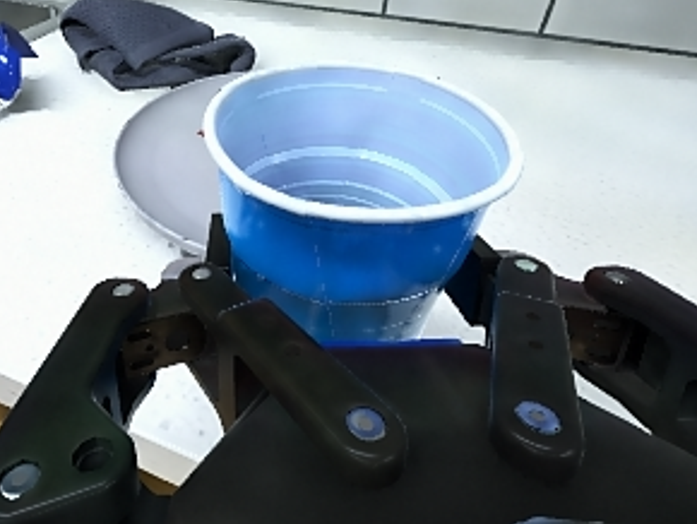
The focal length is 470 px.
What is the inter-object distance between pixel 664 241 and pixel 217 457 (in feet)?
1.186

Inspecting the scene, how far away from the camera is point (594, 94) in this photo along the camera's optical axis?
1.724 feet

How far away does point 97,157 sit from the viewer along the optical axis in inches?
12.97

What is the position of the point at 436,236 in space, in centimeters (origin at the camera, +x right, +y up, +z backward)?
(1.6, 0.8, -11.1)

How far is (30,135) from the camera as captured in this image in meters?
0.335

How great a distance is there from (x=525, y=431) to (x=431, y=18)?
0.673 metres

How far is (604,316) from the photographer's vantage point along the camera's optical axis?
5.12 inches

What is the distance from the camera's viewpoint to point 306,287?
0.381ft

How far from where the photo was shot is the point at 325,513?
0.233 feet

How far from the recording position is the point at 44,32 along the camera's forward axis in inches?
18.95

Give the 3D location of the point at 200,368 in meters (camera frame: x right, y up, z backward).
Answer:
(-0.039, -0.025, -0.118)

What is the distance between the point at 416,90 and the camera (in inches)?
6.01
